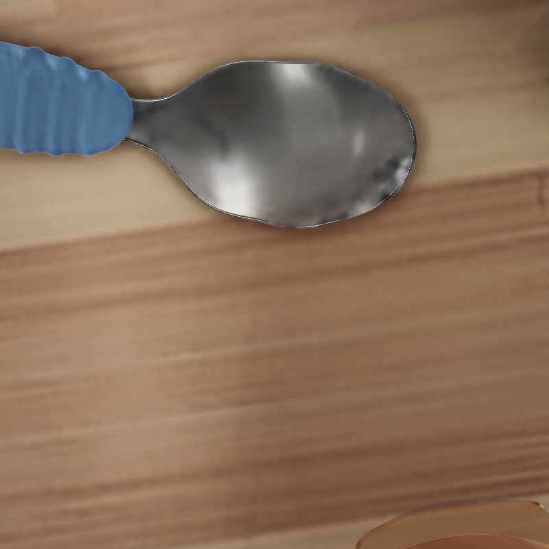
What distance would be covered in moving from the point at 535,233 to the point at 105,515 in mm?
97

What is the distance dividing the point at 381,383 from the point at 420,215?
0.108ft

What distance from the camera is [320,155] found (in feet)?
0.505

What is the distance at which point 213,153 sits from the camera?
155mm

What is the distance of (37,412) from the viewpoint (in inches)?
6.00

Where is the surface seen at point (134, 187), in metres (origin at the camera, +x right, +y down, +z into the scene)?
(-0.027, -0.017, 0.157)

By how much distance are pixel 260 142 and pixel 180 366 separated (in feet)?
0.149

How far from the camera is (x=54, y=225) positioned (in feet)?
0.511

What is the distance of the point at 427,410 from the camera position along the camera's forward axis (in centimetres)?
15.2

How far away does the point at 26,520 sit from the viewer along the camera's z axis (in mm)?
150

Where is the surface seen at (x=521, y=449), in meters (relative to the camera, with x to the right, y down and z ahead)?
(0.046, 0.033, 0.151)

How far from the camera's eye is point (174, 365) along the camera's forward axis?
6.03 inches

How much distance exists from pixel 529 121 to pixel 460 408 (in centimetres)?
5.6

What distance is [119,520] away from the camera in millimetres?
150

